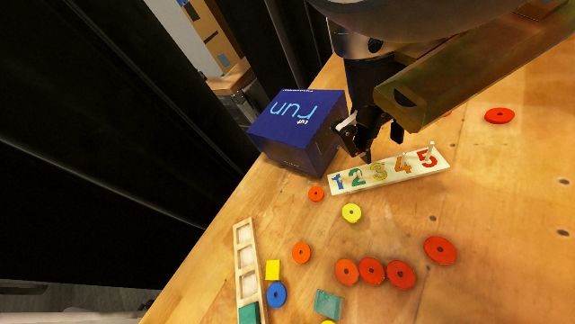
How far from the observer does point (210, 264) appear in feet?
1.330

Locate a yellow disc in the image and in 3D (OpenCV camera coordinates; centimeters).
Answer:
(349, 218), at (11.9, 10.7, 32.9)

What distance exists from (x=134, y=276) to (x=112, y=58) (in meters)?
0.500

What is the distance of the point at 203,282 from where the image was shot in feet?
1.270

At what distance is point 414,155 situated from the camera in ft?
1.132

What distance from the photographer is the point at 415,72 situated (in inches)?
4.51

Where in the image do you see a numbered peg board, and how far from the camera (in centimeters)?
[402, 172], 33.5 centimeters

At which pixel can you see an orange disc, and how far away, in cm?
(352,268), 28.3 cm

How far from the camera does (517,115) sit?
0.321 m

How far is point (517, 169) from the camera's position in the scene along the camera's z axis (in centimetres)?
27.7

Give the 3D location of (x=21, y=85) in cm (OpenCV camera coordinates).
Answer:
(-38.4, -11.1, 24.9)

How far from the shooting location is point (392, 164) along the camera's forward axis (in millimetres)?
353

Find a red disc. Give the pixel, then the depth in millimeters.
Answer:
(449,251), 249 millimeters

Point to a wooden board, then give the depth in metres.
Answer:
(245,243), 0.383 metres

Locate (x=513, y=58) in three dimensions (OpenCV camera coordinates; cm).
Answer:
(14.0, -6.4, 10.7)

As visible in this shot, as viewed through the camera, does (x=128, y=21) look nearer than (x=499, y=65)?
No

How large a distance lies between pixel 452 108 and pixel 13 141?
53.0 cm

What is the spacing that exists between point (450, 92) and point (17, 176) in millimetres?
606

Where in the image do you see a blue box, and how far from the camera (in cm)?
(309, 129), 35.0 cm

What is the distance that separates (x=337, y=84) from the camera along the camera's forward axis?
23.86 inches

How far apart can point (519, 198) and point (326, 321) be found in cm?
34.3

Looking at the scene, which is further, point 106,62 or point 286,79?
point 286,79

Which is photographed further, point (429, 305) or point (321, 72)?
point (321, 72)
